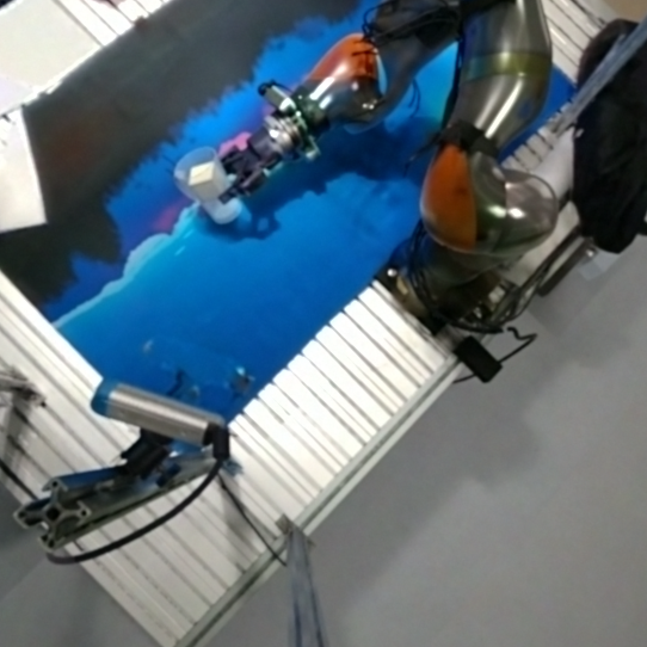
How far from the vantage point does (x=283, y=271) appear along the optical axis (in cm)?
117.2

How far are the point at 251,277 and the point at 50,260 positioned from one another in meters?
0.424

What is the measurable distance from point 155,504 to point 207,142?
80.6 cm

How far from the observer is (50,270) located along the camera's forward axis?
1133mm

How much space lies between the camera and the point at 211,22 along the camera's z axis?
1.291 m

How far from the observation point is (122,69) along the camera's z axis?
1.246 m

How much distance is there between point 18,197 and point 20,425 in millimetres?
486

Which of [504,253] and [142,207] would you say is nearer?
[504,253]

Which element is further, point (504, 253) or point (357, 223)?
point (357, 223)

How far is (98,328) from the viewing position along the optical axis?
1.114m

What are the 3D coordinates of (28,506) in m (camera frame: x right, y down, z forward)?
(-0.162, 0.102, 0.283)

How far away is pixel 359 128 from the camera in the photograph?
3.597 ft

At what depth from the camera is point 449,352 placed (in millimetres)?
1165

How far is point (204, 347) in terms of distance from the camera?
1121mm

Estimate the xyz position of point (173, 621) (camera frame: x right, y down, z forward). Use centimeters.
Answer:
(-30.0, 60.0, 100.1)

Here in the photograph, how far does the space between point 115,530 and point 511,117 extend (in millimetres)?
1040

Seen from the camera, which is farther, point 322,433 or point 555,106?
point 555,106

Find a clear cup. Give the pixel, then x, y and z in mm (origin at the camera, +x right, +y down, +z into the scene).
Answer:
[210,185], at (-217, -264, 1035)
